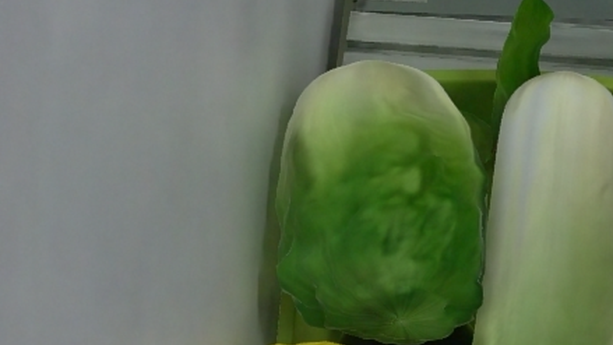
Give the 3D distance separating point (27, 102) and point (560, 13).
approximately 0.88 meters
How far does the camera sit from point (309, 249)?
approximately 1.74 meters
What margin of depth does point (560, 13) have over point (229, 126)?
approximately 0.36 meters
